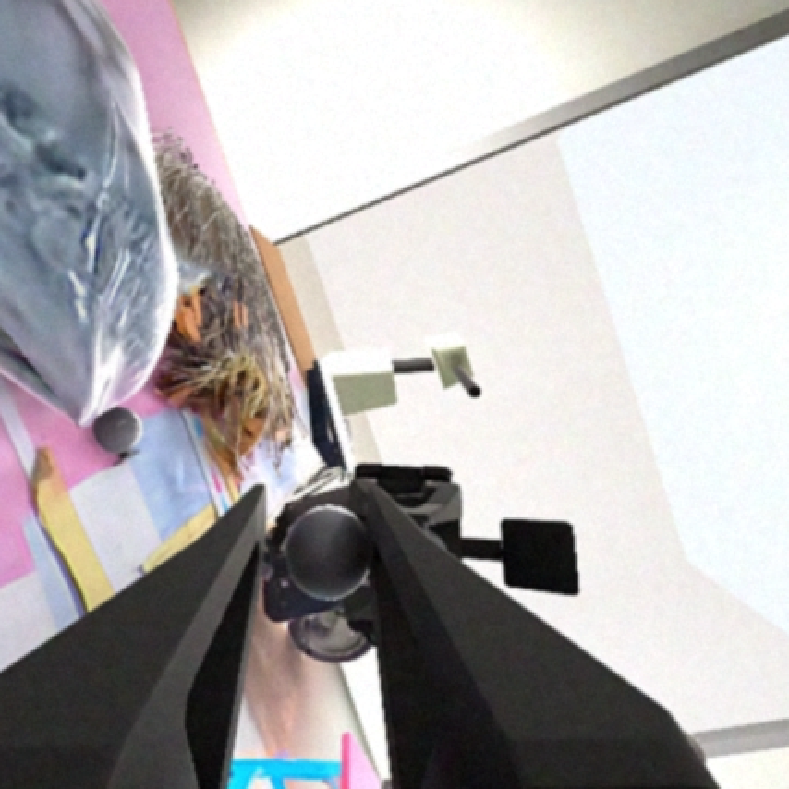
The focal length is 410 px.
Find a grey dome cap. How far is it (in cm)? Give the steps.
Pixel: (331, 533)
Opposite edges: (271, 567), (367, 542)
Size in pixels = sqrt((367 - 271)^2 + (567 - 542)^2) = 99 px
True size ≈ 2.6 cm
Depth = focal length * true size / size in pixels = 410 * 2.6 / 99 = 10.8 cm
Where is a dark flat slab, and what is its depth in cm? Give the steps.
Pixel: (315, 412)
Opposite edges: (306, 380), (330, 469)
Size in pixels = sqrt((330 - 306)^2 + (469 - 380)^2) = 92 px
True size ≈ 13.8 cm
Depth = focal length * true size / size in pixels = 410 * 13.8 / 92 = 61.5 cm
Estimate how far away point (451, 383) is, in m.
1.320
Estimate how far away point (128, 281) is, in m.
0.162
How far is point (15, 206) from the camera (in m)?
0.128
